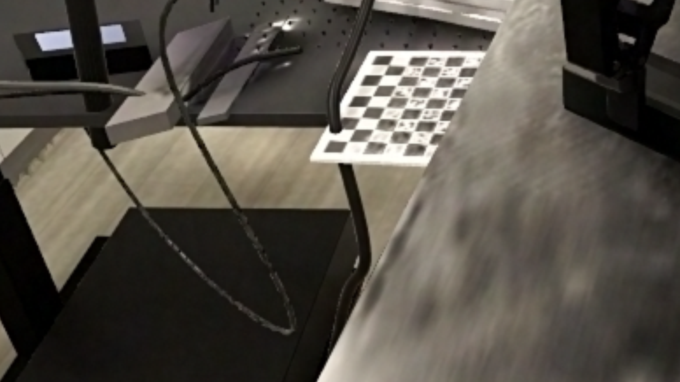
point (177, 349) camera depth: 1.65 m
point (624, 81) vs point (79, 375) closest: Point (624, 81)
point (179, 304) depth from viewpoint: 1.74 m
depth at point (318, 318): 1.70 m
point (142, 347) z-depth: 1.67 m
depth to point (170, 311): 1.73 m
